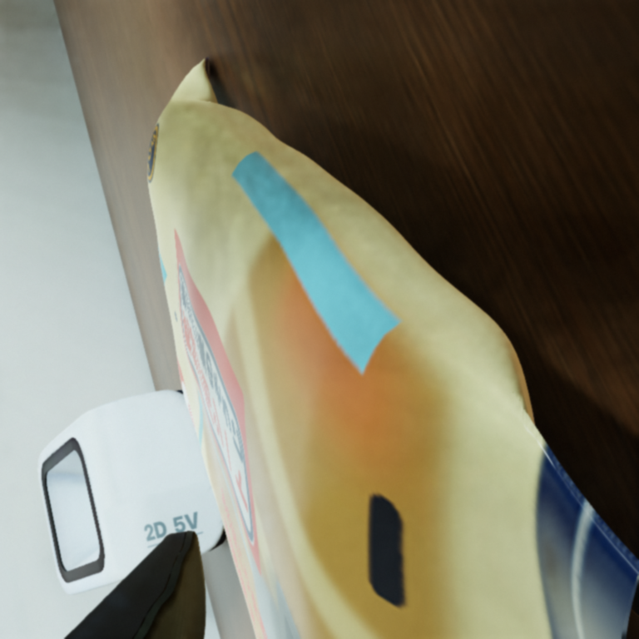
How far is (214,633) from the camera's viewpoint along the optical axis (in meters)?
0.515

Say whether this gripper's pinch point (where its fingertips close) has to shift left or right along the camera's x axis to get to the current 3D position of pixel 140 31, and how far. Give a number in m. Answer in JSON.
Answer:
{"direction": "left", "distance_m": 0.088}

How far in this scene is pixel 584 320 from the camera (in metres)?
0.093

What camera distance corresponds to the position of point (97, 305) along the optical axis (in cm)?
59.9

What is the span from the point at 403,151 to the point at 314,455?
7.1cm

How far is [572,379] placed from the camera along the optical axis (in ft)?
0.319

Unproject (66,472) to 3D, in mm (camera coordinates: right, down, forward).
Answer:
(-154, 93, 438)

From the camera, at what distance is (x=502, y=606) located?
5.9 cm

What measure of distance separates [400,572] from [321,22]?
0.118 meters

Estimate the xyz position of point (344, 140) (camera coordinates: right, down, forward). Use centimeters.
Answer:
(0.5, -3.7, 14.9)

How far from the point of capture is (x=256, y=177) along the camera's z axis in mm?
111

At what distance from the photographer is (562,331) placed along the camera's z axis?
0.097 m

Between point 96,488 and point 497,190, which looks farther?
point 96,488

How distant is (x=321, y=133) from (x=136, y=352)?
0.461 metres

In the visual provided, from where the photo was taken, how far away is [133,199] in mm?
469

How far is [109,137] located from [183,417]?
0.247m

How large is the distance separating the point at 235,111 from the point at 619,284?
103 mm

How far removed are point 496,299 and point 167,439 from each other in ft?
0.960

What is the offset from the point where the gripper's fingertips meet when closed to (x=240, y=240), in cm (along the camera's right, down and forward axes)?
(-1.7, -4.7, 0.9)

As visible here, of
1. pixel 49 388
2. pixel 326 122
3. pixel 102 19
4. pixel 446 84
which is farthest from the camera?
pixel 49 388

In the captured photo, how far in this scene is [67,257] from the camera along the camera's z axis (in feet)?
2.006

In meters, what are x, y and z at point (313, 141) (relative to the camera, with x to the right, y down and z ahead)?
(-0.001, -0.041, 0.165)

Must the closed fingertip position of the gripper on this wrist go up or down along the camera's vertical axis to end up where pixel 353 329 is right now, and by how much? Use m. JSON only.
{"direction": "up", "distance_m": 0.035}

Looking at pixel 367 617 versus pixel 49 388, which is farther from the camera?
pixel 49 388

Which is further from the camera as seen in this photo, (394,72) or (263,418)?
(394,72)

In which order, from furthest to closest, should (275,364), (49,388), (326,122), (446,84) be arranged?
(49,388) > (326,122) > (446,84) > (275,364)

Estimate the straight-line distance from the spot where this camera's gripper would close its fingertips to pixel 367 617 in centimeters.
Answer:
2.8
